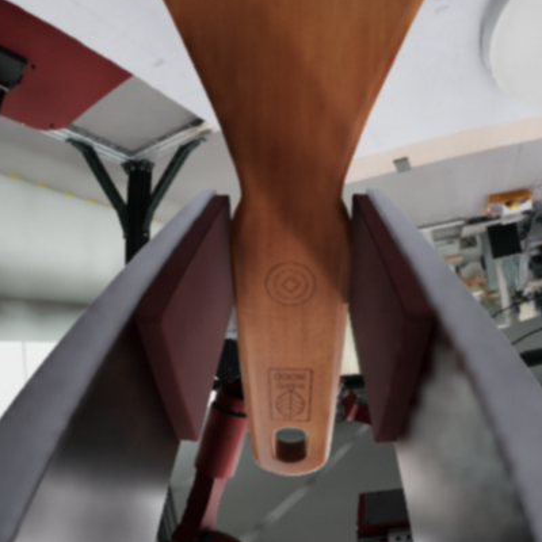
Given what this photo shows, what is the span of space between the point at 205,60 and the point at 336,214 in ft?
0.121

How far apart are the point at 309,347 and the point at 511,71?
0.277 metres

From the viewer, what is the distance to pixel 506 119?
29.5cm

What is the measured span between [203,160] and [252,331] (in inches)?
66.39

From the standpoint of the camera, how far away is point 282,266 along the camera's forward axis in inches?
2.80

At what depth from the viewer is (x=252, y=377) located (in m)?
0.086

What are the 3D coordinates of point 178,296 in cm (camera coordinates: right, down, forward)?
(-1.1, 0.3, 4.1)

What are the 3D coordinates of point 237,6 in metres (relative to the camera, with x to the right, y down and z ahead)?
(-0.006, -0.045, 0.049)

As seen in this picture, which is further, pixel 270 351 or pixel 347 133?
pixel 270 351

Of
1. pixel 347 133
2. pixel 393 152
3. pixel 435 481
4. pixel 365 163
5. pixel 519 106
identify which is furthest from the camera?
pixel 365 163

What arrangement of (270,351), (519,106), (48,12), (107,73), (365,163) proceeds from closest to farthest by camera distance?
(270,351)
(48,12)
(519,106)
(365,163)
(107,73)

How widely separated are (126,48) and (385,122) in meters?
0.238

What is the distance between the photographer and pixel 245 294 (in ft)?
0.245

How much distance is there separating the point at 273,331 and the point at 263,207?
0.028 m

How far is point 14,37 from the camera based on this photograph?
1.338 feet

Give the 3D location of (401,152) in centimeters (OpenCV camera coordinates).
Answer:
(16.1, -14.7, 40.8)

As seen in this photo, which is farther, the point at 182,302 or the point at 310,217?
the point at 310,217

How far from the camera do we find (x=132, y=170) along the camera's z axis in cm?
149.9

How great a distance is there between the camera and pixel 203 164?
66.38 inches

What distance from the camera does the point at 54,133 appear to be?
3.822 feet

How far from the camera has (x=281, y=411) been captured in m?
0.092

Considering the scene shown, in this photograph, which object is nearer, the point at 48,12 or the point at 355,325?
the point at 355,325
